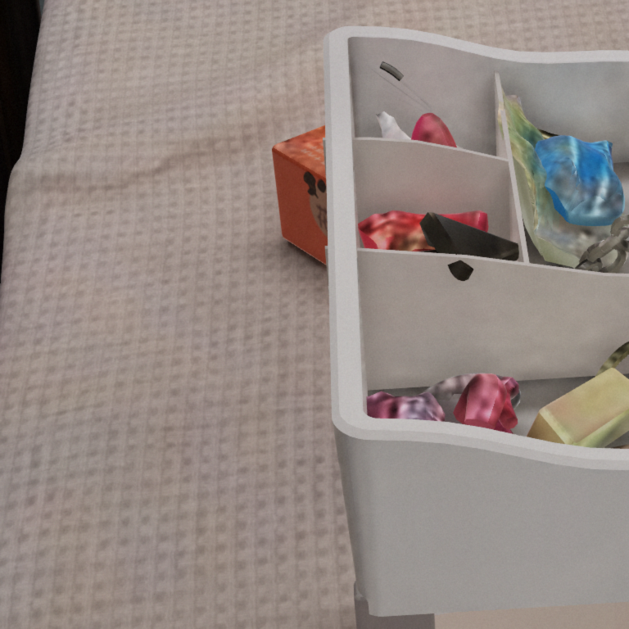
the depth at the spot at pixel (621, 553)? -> 54.0 cm
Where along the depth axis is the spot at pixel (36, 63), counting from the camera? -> 121.2 cm
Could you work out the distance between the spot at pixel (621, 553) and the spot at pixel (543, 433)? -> 4.8 cm
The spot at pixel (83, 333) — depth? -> 98.5 cm
